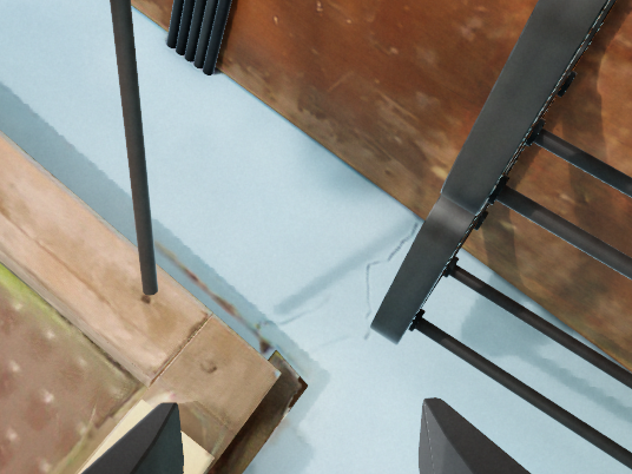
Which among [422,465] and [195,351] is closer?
[422,465]

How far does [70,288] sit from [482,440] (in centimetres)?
42.3

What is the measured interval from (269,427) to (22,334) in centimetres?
18.5

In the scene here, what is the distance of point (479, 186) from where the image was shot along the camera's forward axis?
323mm

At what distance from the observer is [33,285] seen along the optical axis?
0.472 metres

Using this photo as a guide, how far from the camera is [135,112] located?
0.358 metres

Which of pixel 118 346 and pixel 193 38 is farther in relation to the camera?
pixel 193 38

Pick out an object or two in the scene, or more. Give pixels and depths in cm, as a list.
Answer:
- black rod [129,83]: 34.8 cm

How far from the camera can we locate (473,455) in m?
0.087

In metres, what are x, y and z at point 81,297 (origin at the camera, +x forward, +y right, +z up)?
(0.468, -0.161, -0.042)

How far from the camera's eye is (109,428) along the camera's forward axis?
44.9 cm

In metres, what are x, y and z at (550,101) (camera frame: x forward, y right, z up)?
(0.405, 0.140, 0.081)

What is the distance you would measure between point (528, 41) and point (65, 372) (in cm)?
36.0

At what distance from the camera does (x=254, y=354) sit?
489 millimetres

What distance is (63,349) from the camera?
0.466 meters

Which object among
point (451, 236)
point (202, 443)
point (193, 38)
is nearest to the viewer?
point (451, 236)

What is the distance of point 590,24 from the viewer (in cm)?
24.6

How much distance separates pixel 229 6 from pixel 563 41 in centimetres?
41.0
